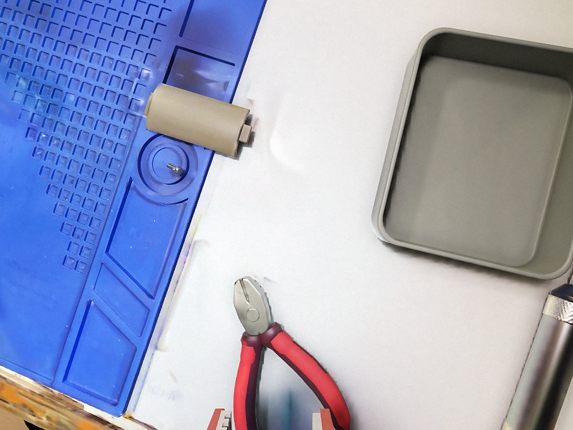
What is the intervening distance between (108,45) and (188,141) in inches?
3.36

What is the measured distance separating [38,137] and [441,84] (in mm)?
255

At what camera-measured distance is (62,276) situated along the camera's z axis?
0.638 feet

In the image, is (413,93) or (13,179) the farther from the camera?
(13,179)

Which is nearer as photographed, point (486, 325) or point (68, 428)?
point (486, 325)

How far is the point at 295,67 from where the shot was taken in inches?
7.11

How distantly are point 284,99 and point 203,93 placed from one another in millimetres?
51

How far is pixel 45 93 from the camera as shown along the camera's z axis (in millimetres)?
198

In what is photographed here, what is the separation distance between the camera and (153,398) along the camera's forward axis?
19.0 centimetres

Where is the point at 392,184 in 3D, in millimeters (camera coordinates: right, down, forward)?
(62, -18, 171)

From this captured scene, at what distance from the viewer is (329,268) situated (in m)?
0.178

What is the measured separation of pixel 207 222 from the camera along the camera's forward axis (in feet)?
0.612

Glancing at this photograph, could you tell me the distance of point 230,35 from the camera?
0.184 metres

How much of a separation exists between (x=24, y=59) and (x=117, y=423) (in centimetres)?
24.5

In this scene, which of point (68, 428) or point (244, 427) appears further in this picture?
point (68, 428)

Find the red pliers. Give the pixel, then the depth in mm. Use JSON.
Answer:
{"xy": [260, 324], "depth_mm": 172}

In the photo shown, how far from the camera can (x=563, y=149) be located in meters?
0.158

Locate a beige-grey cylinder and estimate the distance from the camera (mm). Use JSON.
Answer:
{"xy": [178, 116], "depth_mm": 177}

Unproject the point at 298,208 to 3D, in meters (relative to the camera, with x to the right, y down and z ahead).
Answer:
(0.008, -0.004, 0.180)
